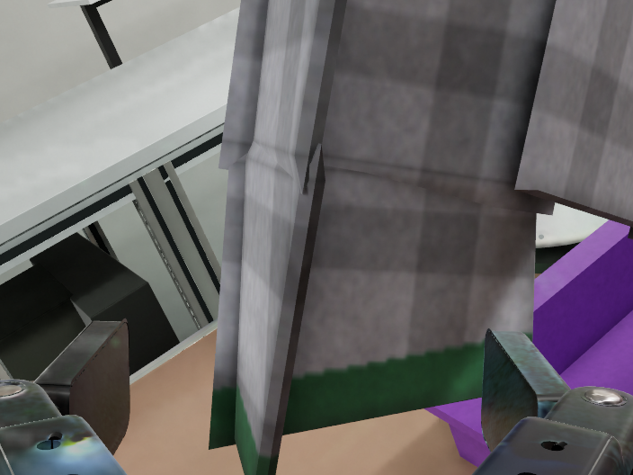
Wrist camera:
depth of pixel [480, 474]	8 cm.
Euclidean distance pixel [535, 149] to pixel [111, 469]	12 cm.
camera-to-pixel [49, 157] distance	143 cm.
